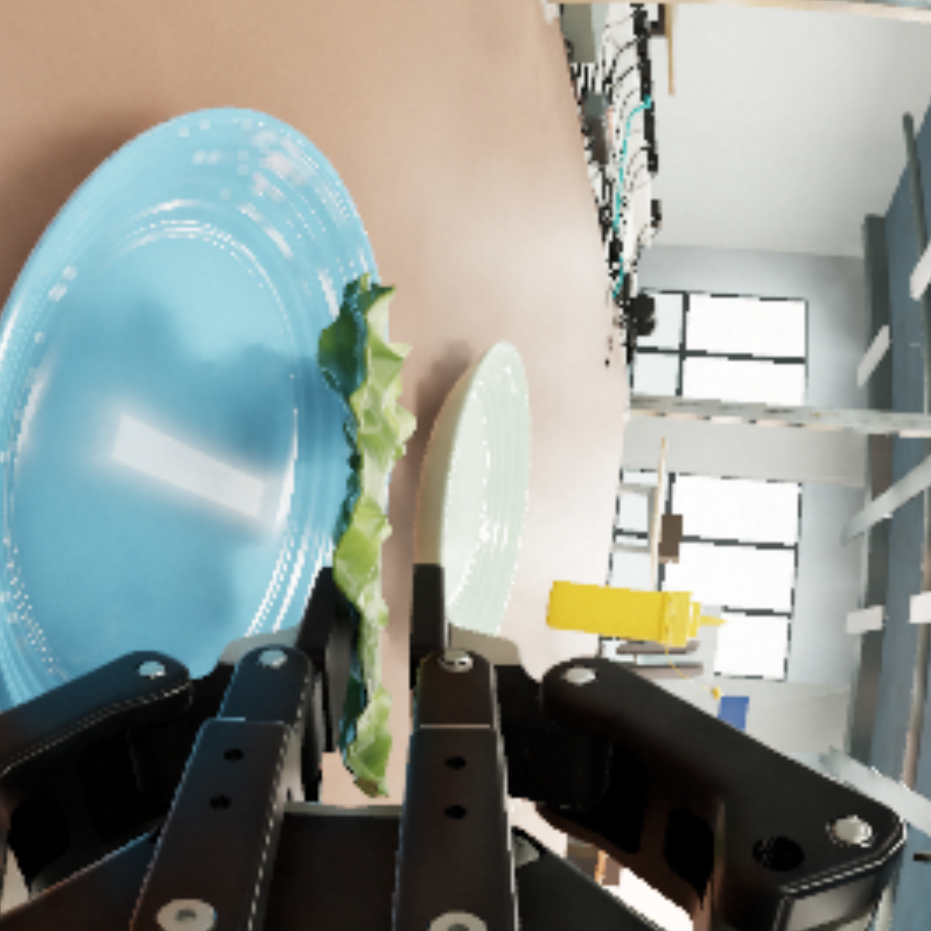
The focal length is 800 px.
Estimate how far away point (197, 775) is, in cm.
7.9
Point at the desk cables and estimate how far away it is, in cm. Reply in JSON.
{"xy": [642, 50], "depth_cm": 118.5}
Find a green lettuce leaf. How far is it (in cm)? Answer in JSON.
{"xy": [351, 341], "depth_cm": 20.4}
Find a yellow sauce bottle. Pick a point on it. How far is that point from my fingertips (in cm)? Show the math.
Where the fingertips would meet: pixel (383, 609), depth ≈ 16.1 cm
Yellow sauce bottle: pixel (614, 607), depth ≈ 86.2 cm
Ahead = object depth − fingertip depth = 86.2 − 16.1 = 70.1 cm
Right of the fingertips ≈ 15.5 cm
Down from the fingertips ≈ 21.8 cm
Total distance = √(ahead² + right² + down²) = √(70.1² + 15.5² + 21.8²) = 75.0 cm
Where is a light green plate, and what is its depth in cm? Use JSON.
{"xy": [460, 505], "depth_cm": 48.8}
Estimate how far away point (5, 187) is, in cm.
14.3
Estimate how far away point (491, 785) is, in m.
0.082
